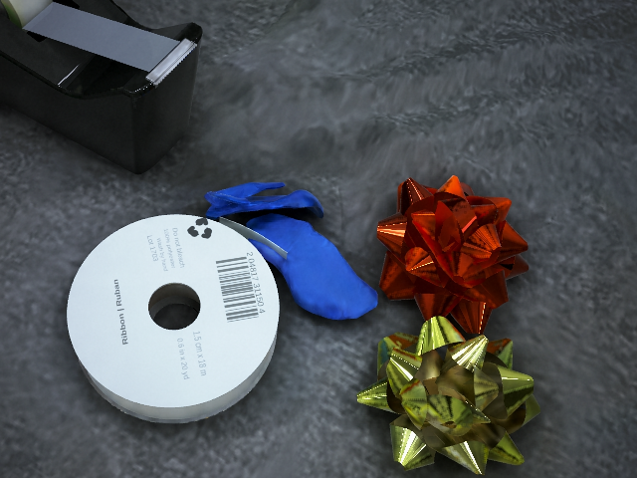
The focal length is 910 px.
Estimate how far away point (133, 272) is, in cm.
36.0
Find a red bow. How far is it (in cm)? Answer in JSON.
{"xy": [450, 272], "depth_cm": 36.6}
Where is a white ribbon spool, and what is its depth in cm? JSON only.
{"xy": [110, 281], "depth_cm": 35.8}
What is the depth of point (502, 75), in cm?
45.1
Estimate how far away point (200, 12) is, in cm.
45.4
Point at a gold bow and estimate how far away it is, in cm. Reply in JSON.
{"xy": [452, 422], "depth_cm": 35.4}
